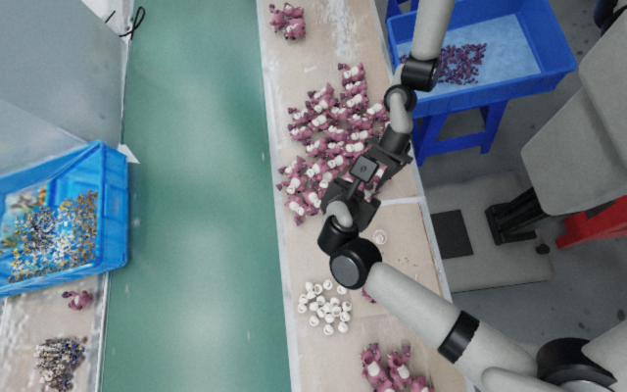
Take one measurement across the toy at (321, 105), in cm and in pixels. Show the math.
Actual size: about 8.1 cm
Edges: (312, 109), (335, 101)
Size in pixels = sqrt((335 - 312)^2 + (109 - 101)^2) = 24 px
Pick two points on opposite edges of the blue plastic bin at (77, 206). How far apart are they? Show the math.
Actual size: about 44.2 cm
Edges: (64, 150), (64, 281)
Size in pixels = 281 - 150 = 131 px
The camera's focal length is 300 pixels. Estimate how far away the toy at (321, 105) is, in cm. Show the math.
Distance from the camera = focal length * actual size / size in pixels = 300 * 8.1 / 24 = 101.2 cm
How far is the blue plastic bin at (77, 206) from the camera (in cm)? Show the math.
Distance from the camera = focal length * actual size / size in pixels = 300 * 44.2 / 131 = 101.2 cm
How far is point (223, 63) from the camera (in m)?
1.153
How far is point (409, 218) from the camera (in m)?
0.830
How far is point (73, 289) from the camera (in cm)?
100.6
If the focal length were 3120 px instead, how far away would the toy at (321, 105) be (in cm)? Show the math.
Distance from the camera = focal length * actual size / size in pixels = 3120 * 8.1 / 24 = 1053.0 cm
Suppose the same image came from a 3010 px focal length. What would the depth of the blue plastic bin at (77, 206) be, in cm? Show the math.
Distance from the camera = focal length * actual size / size in pixels = 3010 * 44.2 / 131 = 1015.6 cm
